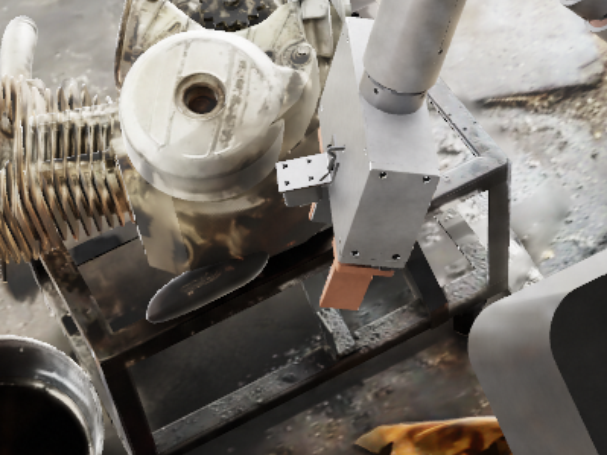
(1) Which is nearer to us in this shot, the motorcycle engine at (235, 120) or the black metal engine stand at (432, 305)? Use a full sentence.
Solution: In the comparison between the motorcycle engine at (235, 120) and the black metal engine stand at (432, 305), the closer to the camera is the motorcycle engine.
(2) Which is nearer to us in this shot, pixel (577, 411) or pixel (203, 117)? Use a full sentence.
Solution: In the comparison between pixel (577, 411) and pixel (203, 117), the closer to the camera is pixel (577, 411).
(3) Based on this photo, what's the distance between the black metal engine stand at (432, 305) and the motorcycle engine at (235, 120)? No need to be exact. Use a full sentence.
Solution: The motorcycle engine at (235, 120) lies at a distance from the black metal engine stand at (432, 305) of about 0.4 m.
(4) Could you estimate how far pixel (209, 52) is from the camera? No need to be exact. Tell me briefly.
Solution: Pixel (209, 52) lies at roughly 1.2 m from the camera.
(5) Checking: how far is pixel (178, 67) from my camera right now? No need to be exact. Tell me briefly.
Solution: From the lens, pixel (178, 67) is about 1.2 m away.
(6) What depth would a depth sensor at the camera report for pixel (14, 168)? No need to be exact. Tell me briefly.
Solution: In camera coordinates, pixel (14, 168) has a depth of 1.3 m.
